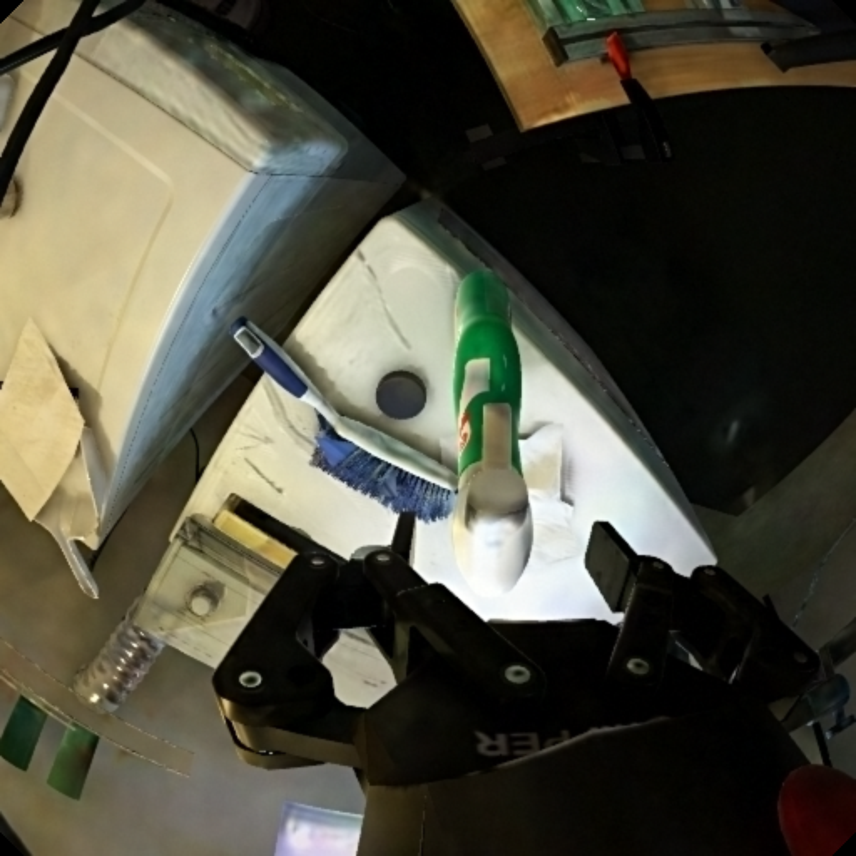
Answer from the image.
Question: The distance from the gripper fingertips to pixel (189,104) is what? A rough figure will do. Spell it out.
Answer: Fourteen inches

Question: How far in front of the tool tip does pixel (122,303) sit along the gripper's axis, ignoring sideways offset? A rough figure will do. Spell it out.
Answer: Five inches

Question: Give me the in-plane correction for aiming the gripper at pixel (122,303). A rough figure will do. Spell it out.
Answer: Left by twelve inches, up by five inches

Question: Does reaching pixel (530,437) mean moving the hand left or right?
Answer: Right

